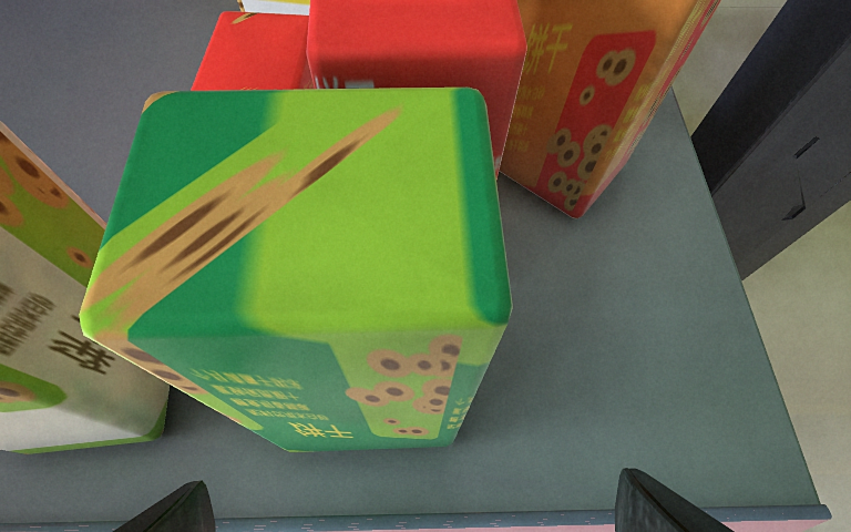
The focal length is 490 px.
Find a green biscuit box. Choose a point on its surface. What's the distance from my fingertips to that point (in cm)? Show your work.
Where the fingertips would meet: at (410, 506), depth ≈ 9.3 cm
Green biscuit box: at (223, 268), depth ≈ 6.3 cm
Ahead = object depth − fingertip depth = 6.3 − 9.3 = -3.0 cm
Right of the fingertips ≈ -2.3 cm
Down from the fingertips ≈ -4.5 cm
Straight-line distance = √(ahead² + right² + down²) = √((-3.0)² + (-2.3)² + (-4.5)²) = 5.9 cm
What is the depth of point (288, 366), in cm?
7.3
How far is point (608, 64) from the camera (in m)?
0.140
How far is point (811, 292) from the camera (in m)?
0.381
